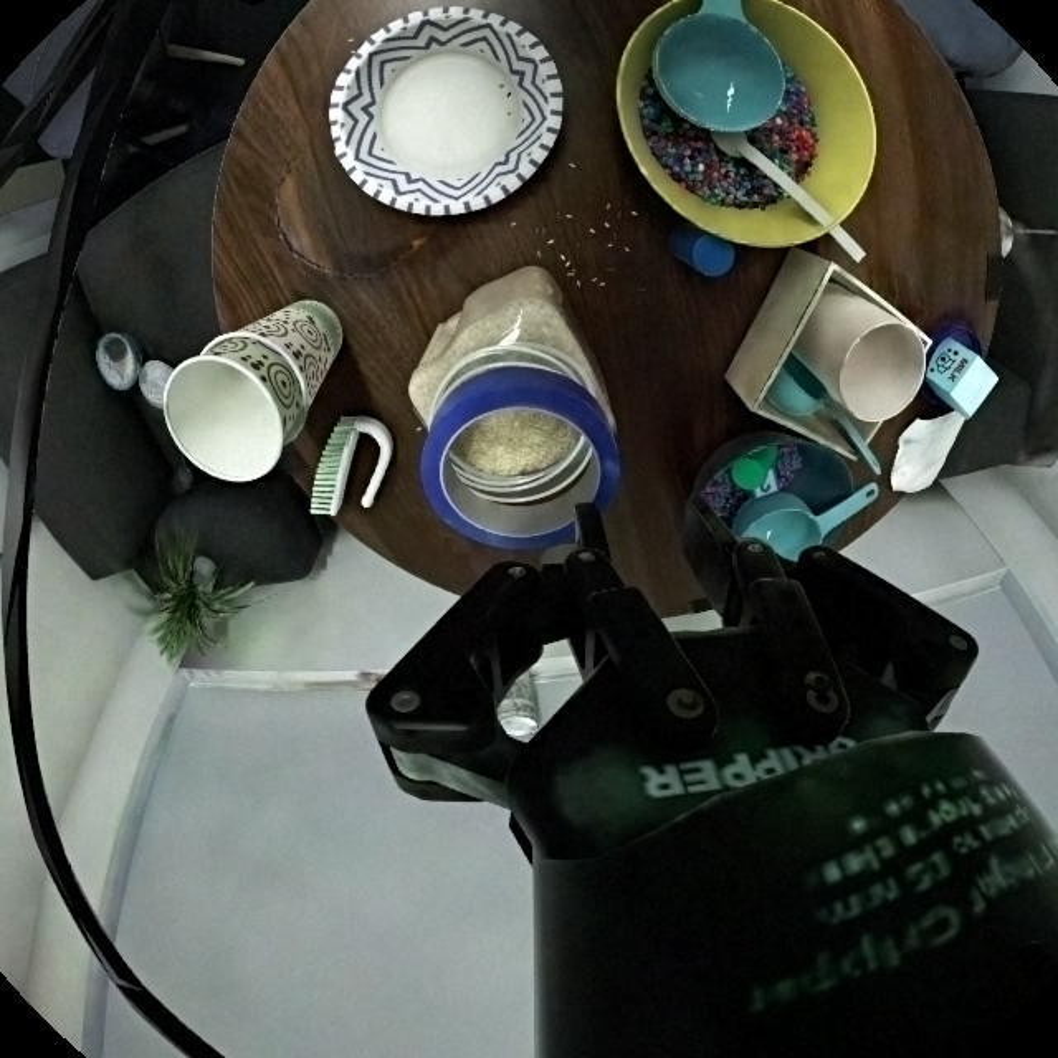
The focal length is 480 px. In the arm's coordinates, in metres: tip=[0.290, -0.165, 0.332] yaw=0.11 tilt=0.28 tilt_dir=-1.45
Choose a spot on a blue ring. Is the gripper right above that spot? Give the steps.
Blue ring: at (587, 417)
Where the gripper would land: (579, 320)
Error right in the picture ≈ -0.013 m
Error up in the picture ≈ 0.008 m, after correcting for the viewing angle (in raw pixels, the point is below the landing spot)
Picture right, in the arm's axes = (cos(yaw), sin(yaw)) = (cos(0.11), sin(0.11)) = (0.994, 0.110)
Picture up, in the arm's axes = (-sin(yaw), cos(yaw)) = (-0.110, 0.994)
Move = error right · picture right + error up · picture up = -0.013 · (0.994, 0.110) + 0.008 · (-0.110, 0.994) = (-0.014, 0.007) m
New position = tip + move = (0.290, -0.165) + (-0.014, 0.007) = (0.276, -0.158) m
Distance to move = √((-0.014)² + 0.007²) = 0.016 m
Lined up (within 0.02 m)? 0.016 < 0.02, so yes
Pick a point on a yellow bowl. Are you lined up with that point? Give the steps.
Yellow bowl: at (852, 142)
Where the gripper would land: (579, 320)
Error right in the picture ≈ 0.182 m
Error up in the picture ≈ 0.167 m
Picture right, in the arm's axes = (cos(yaw), sin(yaw)) = (cos(0.11), sin(0.11)) = (0.994, 0.110)
Picture up, in the arm's axes = (-sin(yaw), cos(yaw)) = (-0.110, 0.994)
Move = error right · picture right + error up · picture up = 0.182 · (0.994, 0.110) + 0.167 · (-0.110, 0.994) = (0.163, 0.186) m
New position = tip + move = (0.290, -0.165) + (0.163, 0.186) = (0.453, 0.021) m
Distance to move = √(0.163² + 0.186²) = 0.247 m
Lined up (within 0.02 m)? 0.247 ≥ 0.02, so no
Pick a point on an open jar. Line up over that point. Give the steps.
Open jar: at (539, 339)
Where the gripper would land: (579, 320)
Error right in the picture ≈ -0.033 m
Error up in the picture ≈ 0.029 m, after correcting for the viewing angle (in raw pixels, the point is below the landing spot)
Picture right, in the arm's axes = (cos(yaw), sin(yaw)) = (cos(0.11), sin(0.11)) = (0.994, 0.110)
Picture up, in the arm's axes = (-sin(yaw), cos(yaw)) = (-0.110, 0.994)
Move = error right · picture right + error up · picture up = -0.033 · (0.994, 0.110) + 0.029 · (-0.110, 0.994) = (-0.036, 0.025) m
New position = tip + move = (0.290, -0.165) + (-0.036, 0.025) = (0.254, -0.140) m
Distance to move = √((-0.036)² + 0.025²) = 0.044 m
Already lined up (within 0.02 m)? 0.044 ≥ 0.02, so no
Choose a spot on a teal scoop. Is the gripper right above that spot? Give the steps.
Teal scoop: at (700, 60)
Where the gripper would land: (579, 320)
Error right in the picture ≈ 0.076 m
Error up in the picture ≈ 0.204 m
Picture right, in the arm's axes = (cos(yaw), sin(yaw)) = (cos(0.11), sin(0.11)) = (0.994, 0.110)
Picture up, in the arm's axes = (-sin(yaw), cos(yaw)) = (-0.110, 0.994)
Move = error right · picture right + error up · picture up = 0.076 · (0.994, 0.110) + 0.204 · (-0.110, 0.994) = (0.053, 0.211) m
New position = tip + move = (0.290, -0.165) + (0.053, 0.211) = (0.343, 0.046) m
Distance to move = √(0.053² + 0.211²) = 0.218 m
Lined up (within 0.02 m)? 0.218 ≥ 0.02, so no
